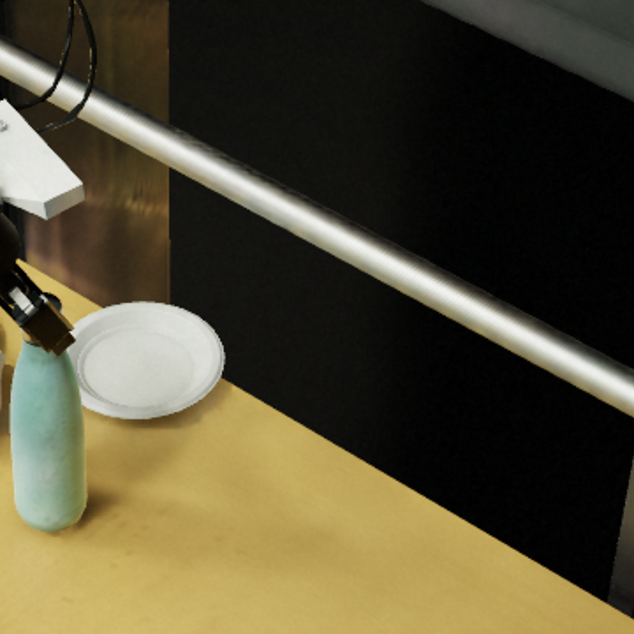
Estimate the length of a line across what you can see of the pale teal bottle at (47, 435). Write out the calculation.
Physical size ≈ 6.7 cm
Edge pixels: (10, 435), (84, 435)
Size in pixels = 84 − 10 = 74 px
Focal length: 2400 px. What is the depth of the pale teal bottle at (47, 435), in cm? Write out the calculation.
Depth = focal length × physical size / size in pixels = 2400 × 6.7 / 74 = 217.3 cm
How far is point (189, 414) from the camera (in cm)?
237.6
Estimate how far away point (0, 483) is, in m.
2.305
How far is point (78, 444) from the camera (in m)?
2.193
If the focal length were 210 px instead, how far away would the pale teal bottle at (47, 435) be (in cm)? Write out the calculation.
Depth = focal length × physical size / size in pixels = 210 × 6.7 / 74 = 19.0 cm
